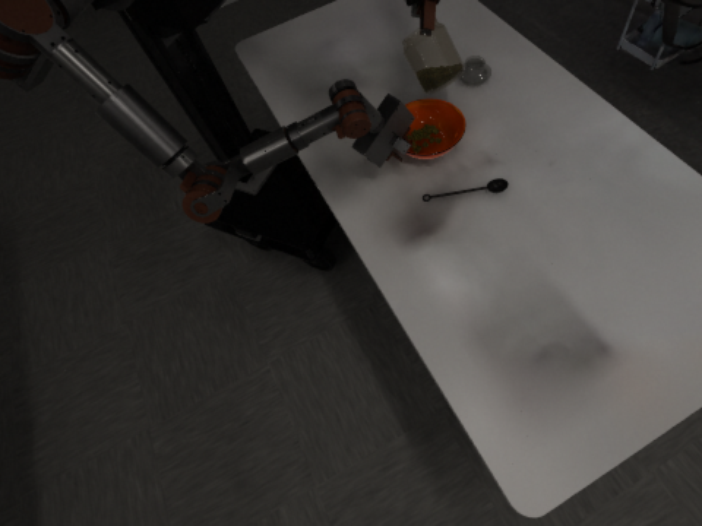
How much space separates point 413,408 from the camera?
155.2 cm

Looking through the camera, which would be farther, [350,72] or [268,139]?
[350,72]

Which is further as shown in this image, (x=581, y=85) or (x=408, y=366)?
(x=408, y=366)

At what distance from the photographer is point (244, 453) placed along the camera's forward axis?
1.602m

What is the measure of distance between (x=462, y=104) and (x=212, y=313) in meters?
1.352

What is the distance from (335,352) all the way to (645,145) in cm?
125.8

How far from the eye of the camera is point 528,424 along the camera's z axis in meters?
0.764

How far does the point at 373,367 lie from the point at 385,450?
303 millimetres

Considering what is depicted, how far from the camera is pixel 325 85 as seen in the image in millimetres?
1336

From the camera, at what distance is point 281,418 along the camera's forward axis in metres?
1.636

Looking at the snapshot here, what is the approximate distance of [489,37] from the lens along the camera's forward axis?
4.294ft

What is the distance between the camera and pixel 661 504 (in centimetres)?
125.2

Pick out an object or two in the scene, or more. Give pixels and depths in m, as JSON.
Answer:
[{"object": "orange bowl", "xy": [451, 132], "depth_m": 1.119}]

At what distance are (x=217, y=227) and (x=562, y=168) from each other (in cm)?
131.0

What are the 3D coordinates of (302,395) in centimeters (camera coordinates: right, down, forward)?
(-18.4, 51.0, 166.3)

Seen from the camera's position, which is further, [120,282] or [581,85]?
[120,282]

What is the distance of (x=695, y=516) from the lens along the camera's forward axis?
4.002ft

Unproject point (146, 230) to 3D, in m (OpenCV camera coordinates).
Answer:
(-1.008, -0.164, 2.229)
